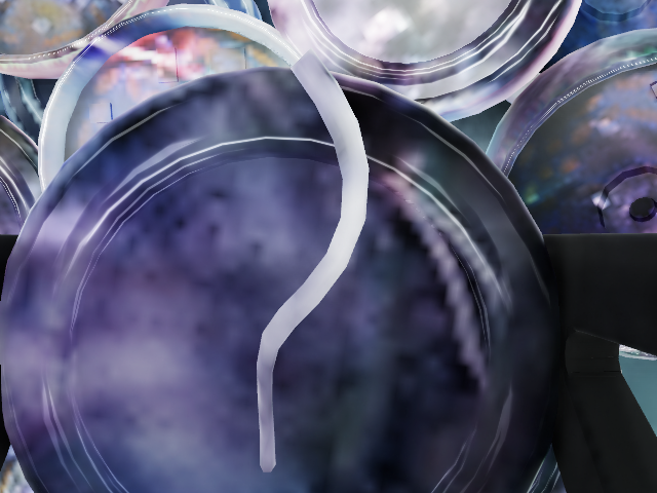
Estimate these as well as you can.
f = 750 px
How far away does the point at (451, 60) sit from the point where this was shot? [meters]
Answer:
Somewhere near 0.139m.
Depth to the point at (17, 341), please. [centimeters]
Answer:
Close to 8.0cm.
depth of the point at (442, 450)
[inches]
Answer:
Roughly 3.2in.
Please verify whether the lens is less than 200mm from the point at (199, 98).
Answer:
Yes
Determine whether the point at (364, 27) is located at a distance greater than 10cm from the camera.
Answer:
Yes
